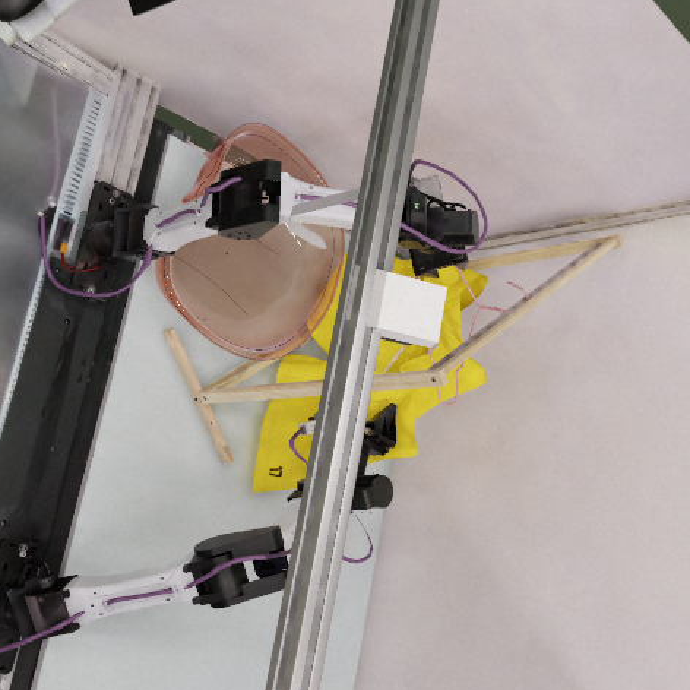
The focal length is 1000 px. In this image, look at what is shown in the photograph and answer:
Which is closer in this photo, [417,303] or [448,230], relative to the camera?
[417,303]

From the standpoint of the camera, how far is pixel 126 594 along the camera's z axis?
1493 millimetres

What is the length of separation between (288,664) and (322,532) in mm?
101

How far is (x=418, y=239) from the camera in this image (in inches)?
60.45

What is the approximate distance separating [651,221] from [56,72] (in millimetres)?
1103

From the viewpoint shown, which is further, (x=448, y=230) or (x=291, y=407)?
(x=291, y=407)

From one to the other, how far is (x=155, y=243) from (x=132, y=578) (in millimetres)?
522

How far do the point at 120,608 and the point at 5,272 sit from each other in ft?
1.863

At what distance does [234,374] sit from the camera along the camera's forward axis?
1933mm

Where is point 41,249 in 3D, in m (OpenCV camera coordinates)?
(-0.490, -0.156, 1.714)

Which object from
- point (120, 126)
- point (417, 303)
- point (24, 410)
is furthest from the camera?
point (120, 126)

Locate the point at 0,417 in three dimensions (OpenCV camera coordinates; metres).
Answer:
(-0.531, 0.114, 1.638)

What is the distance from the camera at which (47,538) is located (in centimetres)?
167.3

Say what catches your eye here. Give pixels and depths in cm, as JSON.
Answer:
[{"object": "wooden clothes rack", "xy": [421, 379], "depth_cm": 147.4}, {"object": "computer mouse", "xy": [8, 2], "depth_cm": 131.9}]

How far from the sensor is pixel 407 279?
0.851 metres

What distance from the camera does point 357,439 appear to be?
0.822 m

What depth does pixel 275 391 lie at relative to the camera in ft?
5.620

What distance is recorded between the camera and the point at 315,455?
32.24 inches
